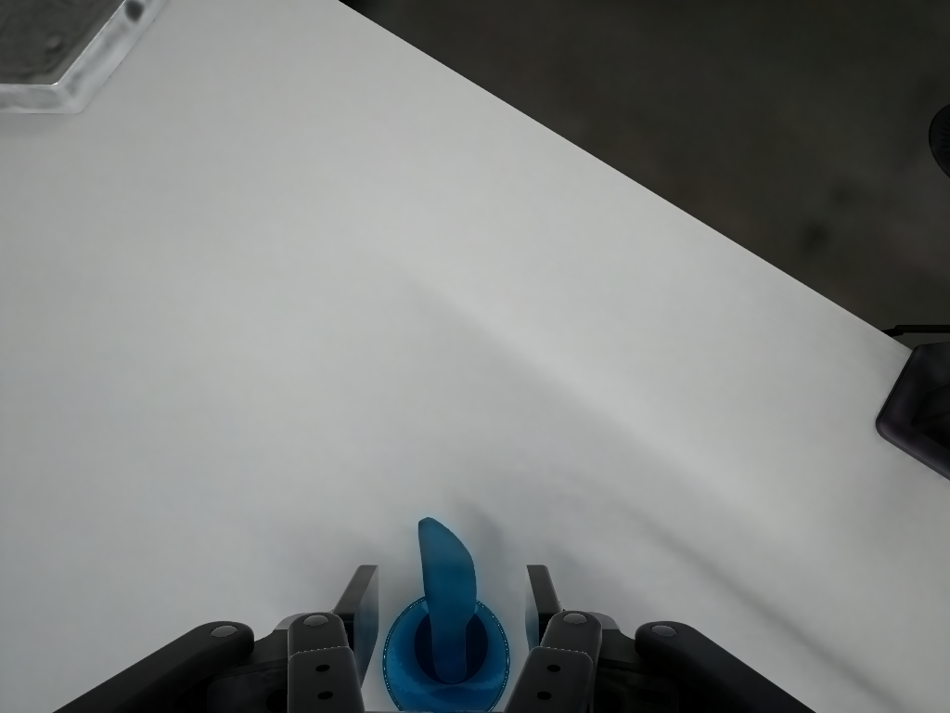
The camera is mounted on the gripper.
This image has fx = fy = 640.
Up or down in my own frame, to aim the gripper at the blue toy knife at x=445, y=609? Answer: Down
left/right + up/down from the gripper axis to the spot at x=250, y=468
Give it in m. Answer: Left 0.091 metres / up 0.021 metres
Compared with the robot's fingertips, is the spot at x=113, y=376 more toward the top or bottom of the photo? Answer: Top
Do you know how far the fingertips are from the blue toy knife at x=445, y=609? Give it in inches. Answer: Around 1.0 inches
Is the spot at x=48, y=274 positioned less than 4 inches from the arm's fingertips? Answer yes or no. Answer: No
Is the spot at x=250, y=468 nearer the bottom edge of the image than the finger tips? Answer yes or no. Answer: No
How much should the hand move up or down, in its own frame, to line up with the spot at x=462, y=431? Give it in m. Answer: Up 0.037 metres
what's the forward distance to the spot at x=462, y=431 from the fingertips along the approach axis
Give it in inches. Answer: Around 3.8 inches
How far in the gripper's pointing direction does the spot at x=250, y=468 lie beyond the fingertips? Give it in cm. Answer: Around 8.9 centimetres
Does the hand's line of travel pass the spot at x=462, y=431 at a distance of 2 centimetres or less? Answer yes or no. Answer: No
